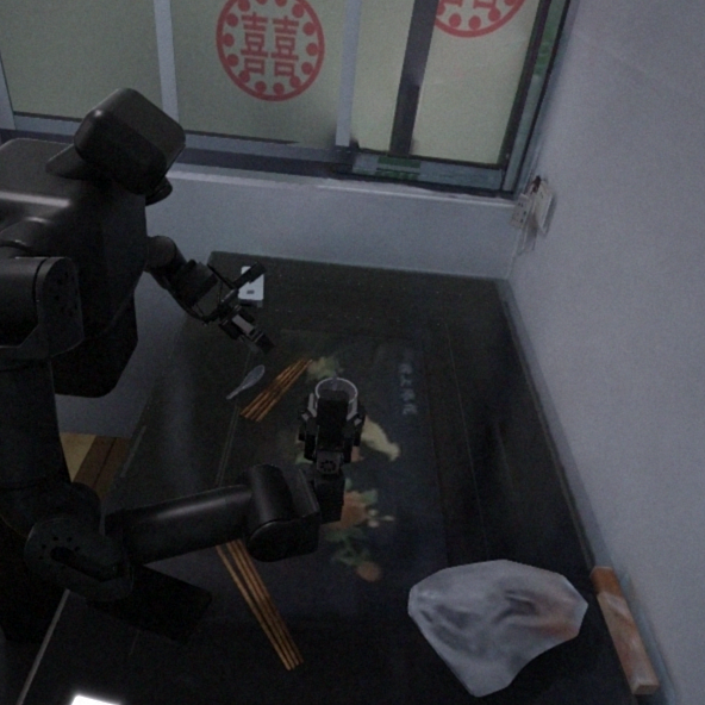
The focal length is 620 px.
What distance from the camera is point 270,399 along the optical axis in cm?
132.5

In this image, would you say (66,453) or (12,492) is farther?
(66,453)

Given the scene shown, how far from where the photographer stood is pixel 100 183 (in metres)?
0.85

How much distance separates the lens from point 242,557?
1.01 metres

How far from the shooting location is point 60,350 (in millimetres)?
708

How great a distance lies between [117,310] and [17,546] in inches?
26.17

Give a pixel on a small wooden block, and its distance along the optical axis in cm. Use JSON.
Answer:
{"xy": [638, 679], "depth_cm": 88.9}

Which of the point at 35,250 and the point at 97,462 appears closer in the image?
the point at 35,250

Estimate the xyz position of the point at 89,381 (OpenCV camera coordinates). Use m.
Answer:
(-0.416, 0.046, 0.979)

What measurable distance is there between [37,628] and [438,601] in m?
1.03

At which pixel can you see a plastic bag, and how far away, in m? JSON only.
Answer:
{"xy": [525, 600], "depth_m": 0.950}

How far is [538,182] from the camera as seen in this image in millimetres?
1634

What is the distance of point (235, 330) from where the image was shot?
4.121 feet

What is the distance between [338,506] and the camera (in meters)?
0.90

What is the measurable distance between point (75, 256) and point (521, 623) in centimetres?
81.5

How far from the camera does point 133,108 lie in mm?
808

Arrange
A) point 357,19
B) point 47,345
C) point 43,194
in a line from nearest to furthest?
1. point 47,345
2. point 43,194
3. point 357,19

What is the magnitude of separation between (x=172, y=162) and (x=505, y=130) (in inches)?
44.56

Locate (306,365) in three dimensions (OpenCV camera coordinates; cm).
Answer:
(-10.7, 2.9, 143.2)
